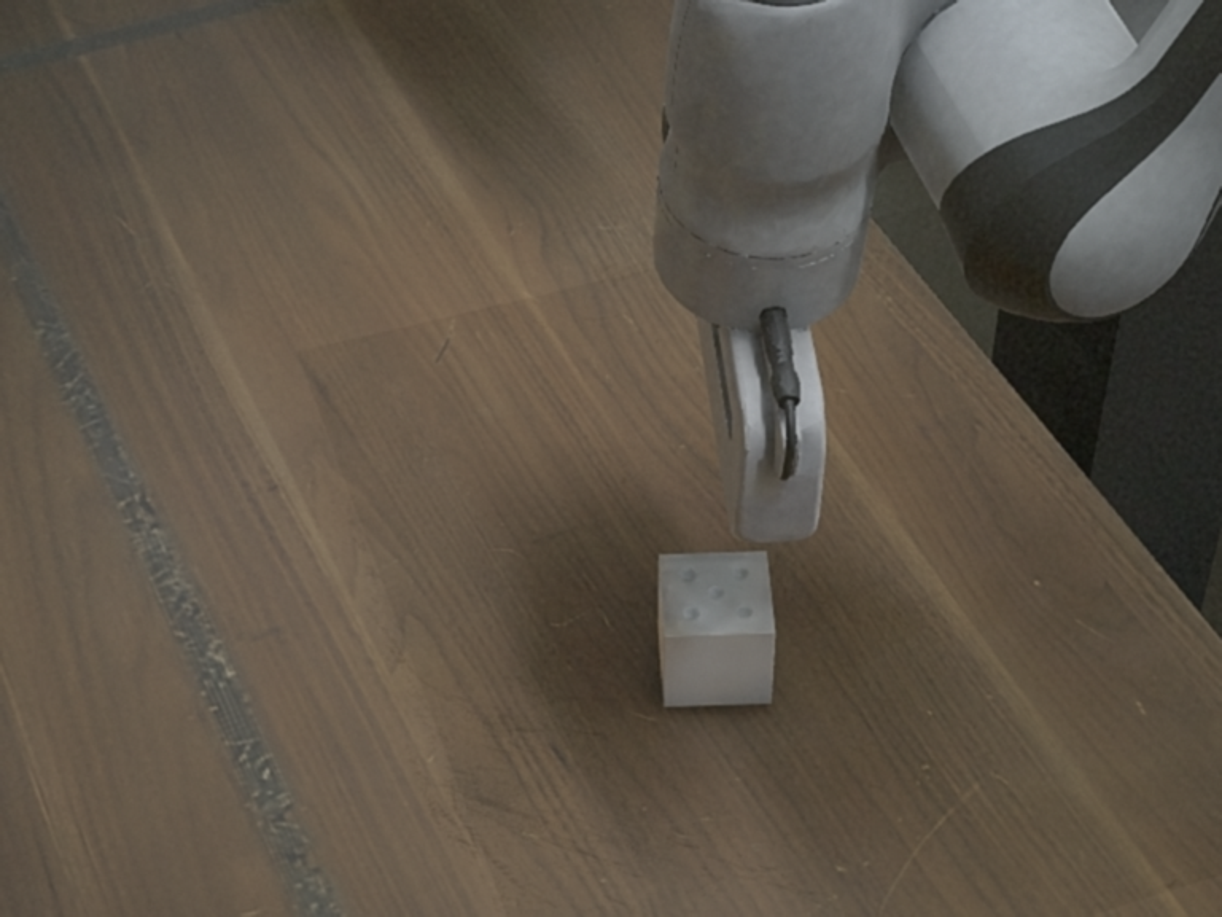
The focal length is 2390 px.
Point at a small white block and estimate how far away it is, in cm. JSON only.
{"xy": [729, 624], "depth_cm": 113.3}
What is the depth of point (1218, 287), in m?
1.68
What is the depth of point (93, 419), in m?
1.32
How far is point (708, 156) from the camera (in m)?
0.91
